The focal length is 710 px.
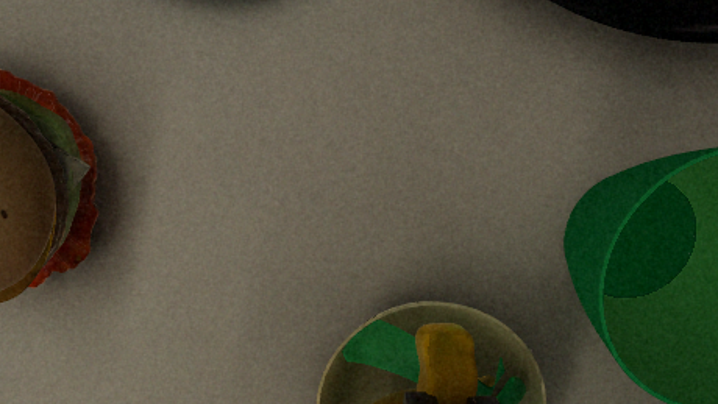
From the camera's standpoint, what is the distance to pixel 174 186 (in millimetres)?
275

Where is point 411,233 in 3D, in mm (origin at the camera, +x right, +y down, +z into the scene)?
(20, 13, 280)

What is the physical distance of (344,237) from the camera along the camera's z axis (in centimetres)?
28.0

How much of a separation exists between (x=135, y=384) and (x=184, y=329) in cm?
3.3

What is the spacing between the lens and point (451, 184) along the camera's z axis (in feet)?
0.914

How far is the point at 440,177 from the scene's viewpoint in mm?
278

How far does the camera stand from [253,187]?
0.276 metres

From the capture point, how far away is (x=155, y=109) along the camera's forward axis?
27.2cm

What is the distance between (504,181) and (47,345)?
195 mm

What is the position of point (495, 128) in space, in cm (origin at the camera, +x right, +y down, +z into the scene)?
(5.0, -2.6, 27.6)

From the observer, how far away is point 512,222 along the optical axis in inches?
11.06

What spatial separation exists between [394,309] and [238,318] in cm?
7.2

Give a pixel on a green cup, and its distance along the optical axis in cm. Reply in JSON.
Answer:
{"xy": [706, 331], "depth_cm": 25.1}

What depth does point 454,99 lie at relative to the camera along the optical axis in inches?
10.82
